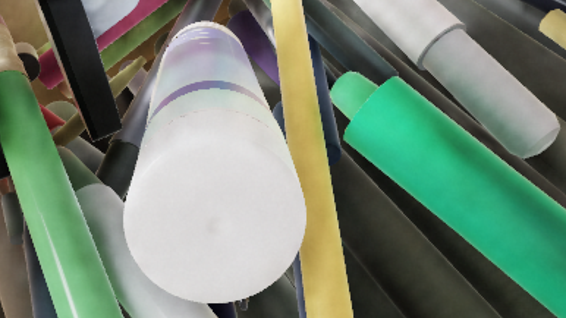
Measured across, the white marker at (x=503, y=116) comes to 0.010 metres.
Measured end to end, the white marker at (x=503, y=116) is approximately 0.029 metres.
